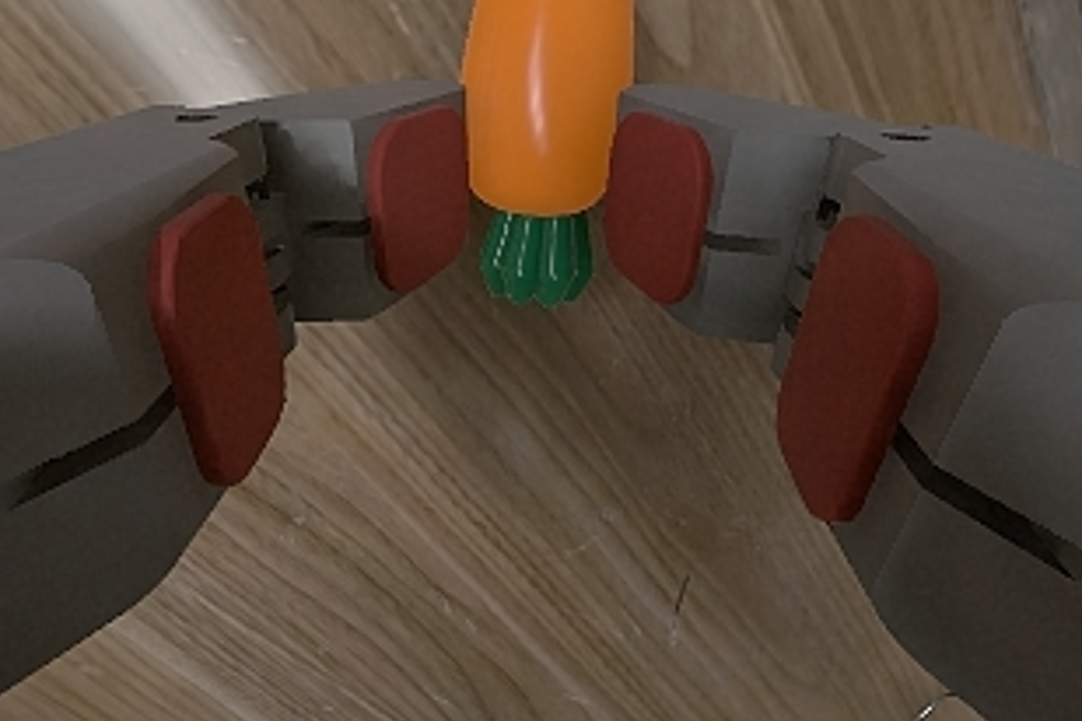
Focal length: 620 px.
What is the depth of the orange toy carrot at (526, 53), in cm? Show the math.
Physical span ~ 3.3 cm
Edges: (466, 41), (632, 74)
Span in the image = sqrt((632 - 466)**2 + (74 - 41)**2) = 169 px
Distance from the camera = focal length * physical span / span in the image = 620 * 3.3 / 169 = 12.1 cm
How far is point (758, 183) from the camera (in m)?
0.093
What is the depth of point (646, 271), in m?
0.115
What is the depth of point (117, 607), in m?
0.061
